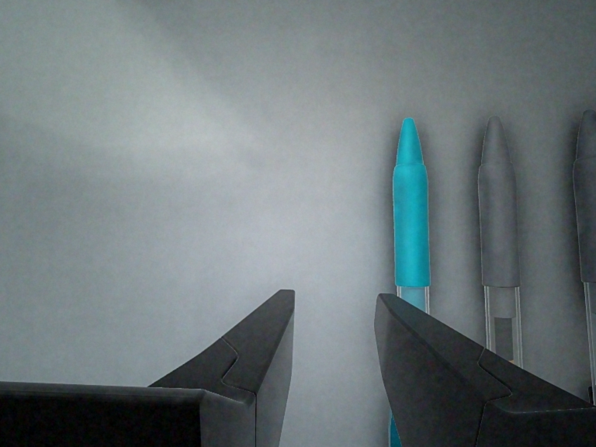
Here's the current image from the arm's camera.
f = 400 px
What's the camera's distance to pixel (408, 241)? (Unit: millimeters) 134
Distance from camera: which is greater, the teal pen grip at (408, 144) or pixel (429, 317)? teal pen grip at (408, 144)
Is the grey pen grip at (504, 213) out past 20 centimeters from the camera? No
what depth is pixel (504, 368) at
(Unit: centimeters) 6.5
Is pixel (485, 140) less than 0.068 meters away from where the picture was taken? No
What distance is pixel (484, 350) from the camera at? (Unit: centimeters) 7.1
